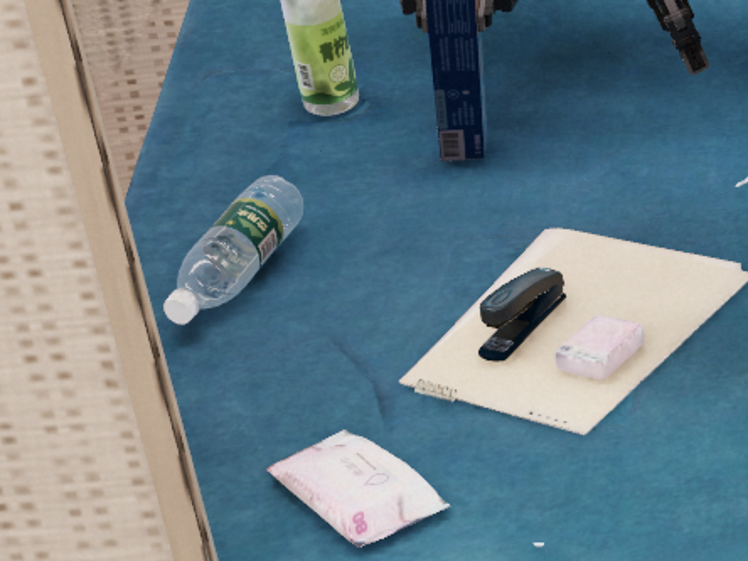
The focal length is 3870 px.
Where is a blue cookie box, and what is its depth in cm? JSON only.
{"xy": [462, 80], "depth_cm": 398.5}
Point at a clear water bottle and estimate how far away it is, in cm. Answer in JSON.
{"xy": [214, 273], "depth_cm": 382.2}
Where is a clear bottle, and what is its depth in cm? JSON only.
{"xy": [336, 93], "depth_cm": 414.4}
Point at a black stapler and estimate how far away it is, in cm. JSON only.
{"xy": [523, 310], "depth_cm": 373.4}
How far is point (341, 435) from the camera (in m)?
3.63
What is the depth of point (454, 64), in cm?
397.5
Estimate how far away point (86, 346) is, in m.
3.23
